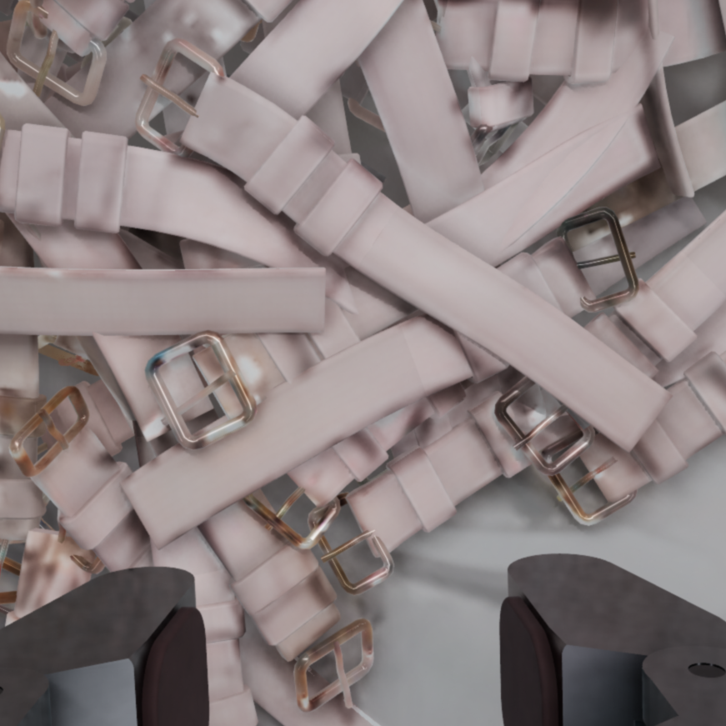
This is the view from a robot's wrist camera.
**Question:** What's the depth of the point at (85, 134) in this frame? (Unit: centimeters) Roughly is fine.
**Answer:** approx. 25 cm

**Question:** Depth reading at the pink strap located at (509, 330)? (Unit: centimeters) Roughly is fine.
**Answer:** approx. 28 cm

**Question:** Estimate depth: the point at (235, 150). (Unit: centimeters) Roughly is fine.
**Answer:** approx. 26 cm

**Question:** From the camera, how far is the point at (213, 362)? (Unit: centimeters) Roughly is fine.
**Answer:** approx. 27 cm

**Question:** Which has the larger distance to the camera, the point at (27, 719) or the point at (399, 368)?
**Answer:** the point at (399, 368)

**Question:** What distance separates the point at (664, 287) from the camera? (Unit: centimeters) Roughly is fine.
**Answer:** approx. 28 cm

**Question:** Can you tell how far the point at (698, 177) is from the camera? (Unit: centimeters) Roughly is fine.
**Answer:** approx. 30 cm

